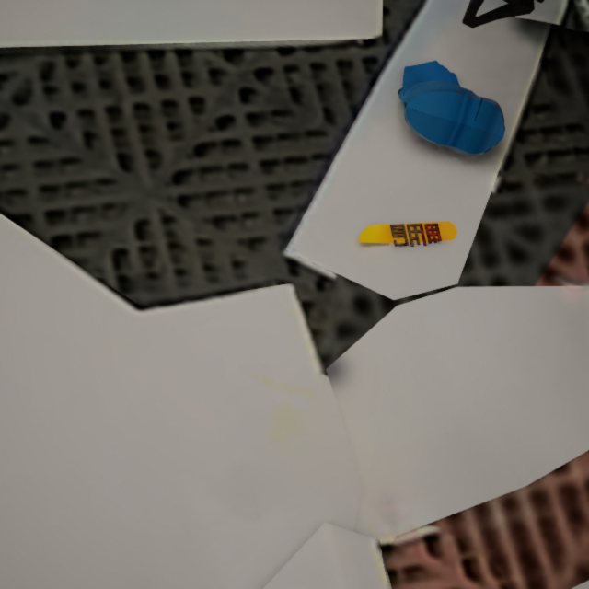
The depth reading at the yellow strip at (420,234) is 2.29 m.
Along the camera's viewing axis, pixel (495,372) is 2.22 m out.
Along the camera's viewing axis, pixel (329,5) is 2.40 m out.
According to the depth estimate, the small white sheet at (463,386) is 2.21 m from the camera.
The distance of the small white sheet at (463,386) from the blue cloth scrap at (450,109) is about 0.32 m.
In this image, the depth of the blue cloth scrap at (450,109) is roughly 2.31 m.
